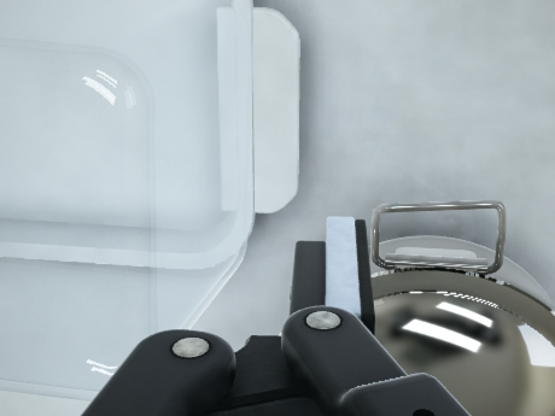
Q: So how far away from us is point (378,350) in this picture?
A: Around 11.5 cm.
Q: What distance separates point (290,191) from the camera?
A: Around 23.9 cm.
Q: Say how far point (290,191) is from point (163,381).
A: Around 13.2 cm.
